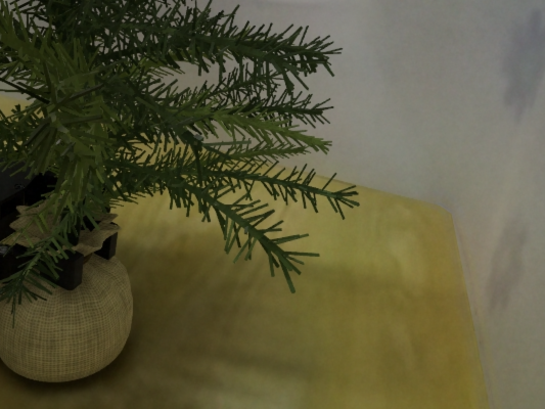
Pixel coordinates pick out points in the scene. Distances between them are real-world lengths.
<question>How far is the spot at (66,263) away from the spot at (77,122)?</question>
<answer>about 14.6 centimetres</answer>
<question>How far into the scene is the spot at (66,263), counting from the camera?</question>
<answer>about 24.2 centimetres</answer>
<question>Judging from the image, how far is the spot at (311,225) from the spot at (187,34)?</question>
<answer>about 28.6 centimetres</answer>
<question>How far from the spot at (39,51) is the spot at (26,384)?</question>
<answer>about 19.8 centimetres</answer>
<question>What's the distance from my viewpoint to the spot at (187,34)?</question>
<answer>about 17.3 centimetres</answer>
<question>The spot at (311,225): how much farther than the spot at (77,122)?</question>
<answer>about 33.0 centimetres</answer>
